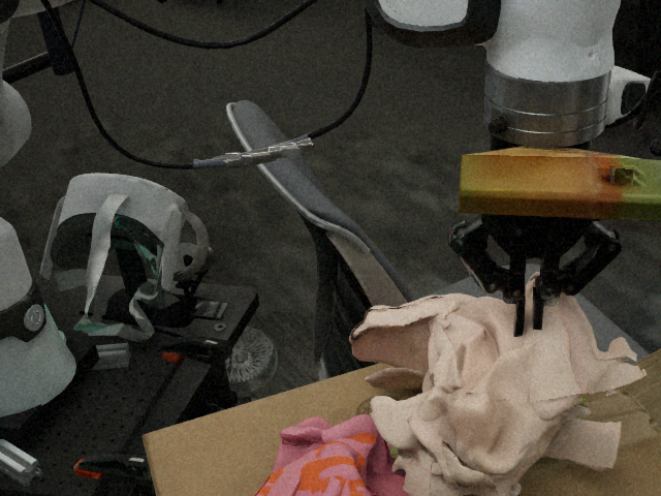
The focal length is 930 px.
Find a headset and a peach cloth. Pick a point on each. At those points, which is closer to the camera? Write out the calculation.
Headset: pixel (113, 207), depth ≈ 124.6 cm
Peach cloth: pixel (511, 397), depth ≈ 72.0 cm
Comparison: 72.0 < 124.6
Closer to the camera: peach cloth
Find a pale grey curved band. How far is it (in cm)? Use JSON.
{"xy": [196, 259], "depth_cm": 135.7}
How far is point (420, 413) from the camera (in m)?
0.738
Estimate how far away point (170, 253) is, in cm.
126.9
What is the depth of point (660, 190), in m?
0.584
